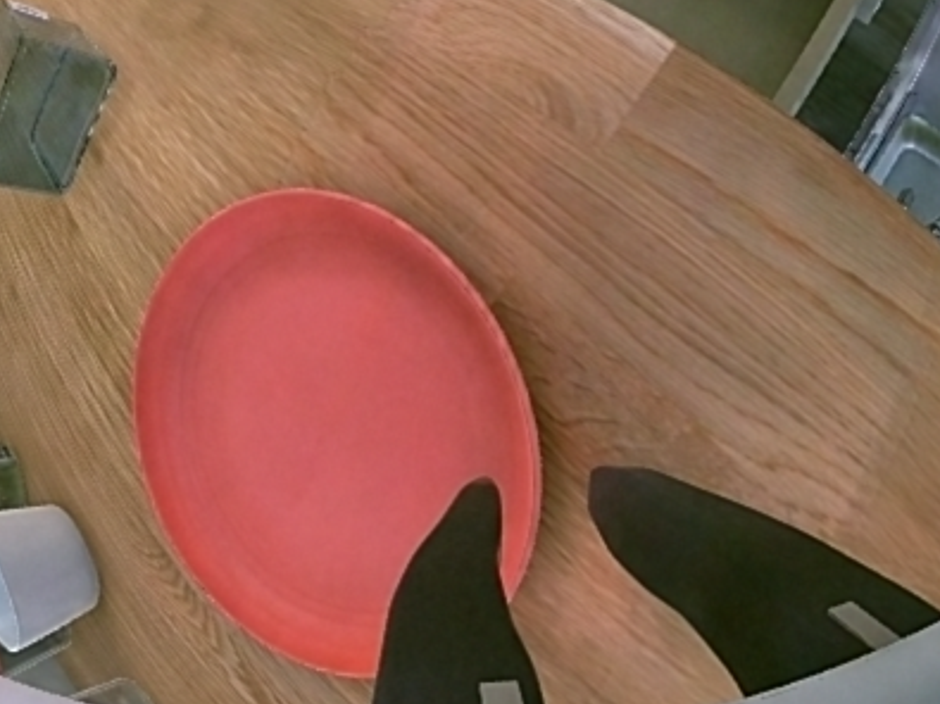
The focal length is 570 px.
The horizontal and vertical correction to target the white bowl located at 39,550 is 29 centimetres left and 12 centimetres down.
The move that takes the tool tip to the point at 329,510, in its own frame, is 7 centimetres left, 4 centimetres down and 8 centimetres forward.
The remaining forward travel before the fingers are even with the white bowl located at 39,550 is 15 centimetres.
